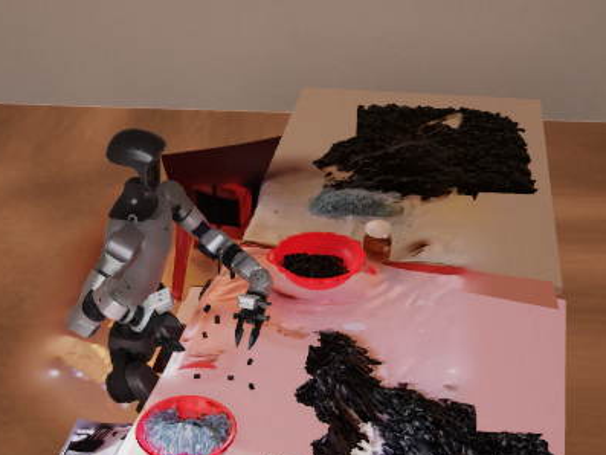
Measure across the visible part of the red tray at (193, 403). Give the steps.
Real size ~ 23.3 cm
Edge pixels: (134, 429), (236, 429)
Apparent size = 236 - 134 = 102 px
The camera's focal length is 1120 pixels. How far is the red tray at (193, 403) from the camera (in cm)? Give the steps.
Distance = focal length * real size / apparent size = 1120 * 23.3 / 102 = 255.8 cm
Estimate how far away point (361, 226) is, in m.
3.297
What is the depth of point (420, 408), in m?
2.578
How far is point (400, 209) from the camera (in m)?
3.346
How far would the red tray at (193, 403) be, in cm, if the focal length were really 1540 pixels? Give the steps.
Distance = focal length * real size / apparent size = 1540 * 23.3 / 102 = 351.8 cm
